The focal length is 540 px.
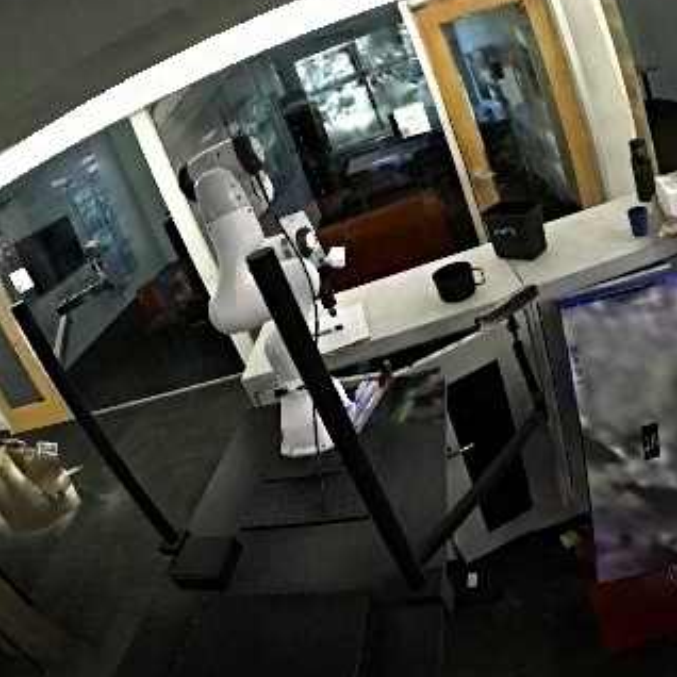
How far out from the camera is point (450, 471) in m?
1.679

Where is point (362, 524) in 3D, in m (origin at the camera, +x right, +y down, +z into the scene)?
(0.048, 0.368, 1.014)

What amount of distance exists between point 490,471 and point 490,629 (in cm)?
114.9

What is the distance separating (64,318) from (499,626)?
1.712 meters

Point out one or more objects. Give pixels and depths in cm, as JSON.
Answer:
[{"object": "tall box", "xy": [652, 433], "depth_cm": 143.7}, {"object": "black bin", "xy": [509, 235], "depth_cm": 161.6}]

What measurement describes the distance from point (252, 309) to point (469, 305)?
711mm

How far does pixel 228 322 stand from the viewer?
1.117m

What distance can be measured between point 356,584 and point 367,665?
0.190 metres

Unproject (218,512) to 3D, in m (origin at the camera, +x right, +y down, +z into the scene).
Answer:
(-0.280, 0.413, 1.202)

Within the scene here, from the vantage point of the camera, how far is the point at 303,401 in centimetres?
119.5

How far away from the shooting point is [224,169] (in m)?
1.101

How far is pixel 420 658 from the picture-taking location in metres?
0.712

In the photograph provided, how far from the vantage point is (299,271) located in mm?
1123

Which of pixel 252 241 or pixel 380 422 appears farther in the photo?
pixel 380 422

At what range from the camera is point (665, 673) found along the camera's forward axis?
1224 mm

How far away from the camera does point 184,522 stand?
2825 mm

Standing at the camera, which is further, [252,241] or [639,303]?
[639,303]

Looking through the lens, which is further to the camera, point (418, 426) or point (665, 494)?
point (665, 494)
